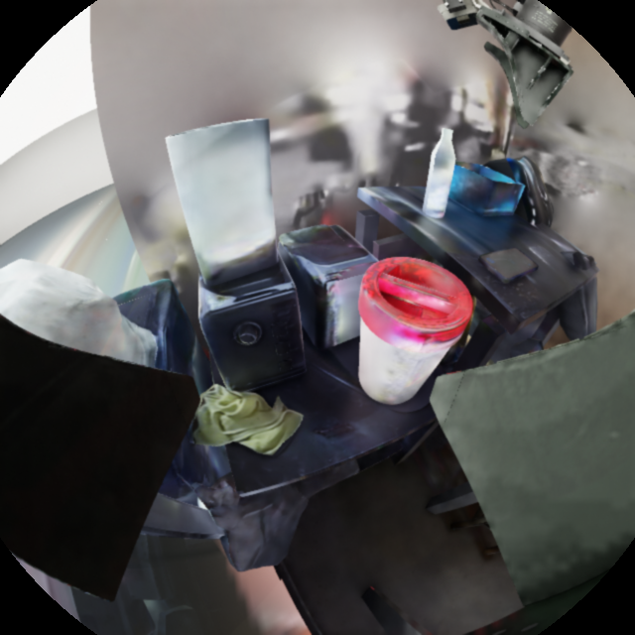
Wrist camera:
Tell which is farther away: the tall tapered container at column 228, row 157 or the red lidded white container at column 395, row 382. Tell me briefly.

The red lidded white container lies farther out.

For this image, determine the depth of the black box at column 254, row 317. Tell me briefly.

I'd say 40.9 cm.

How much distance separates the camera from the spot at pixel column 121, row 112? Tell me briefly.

That's 40.6 cm.

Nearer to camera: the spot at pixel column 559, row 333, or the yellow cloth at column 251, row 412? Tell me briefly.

The closer one is the yellow cloth at column 251, row 412.

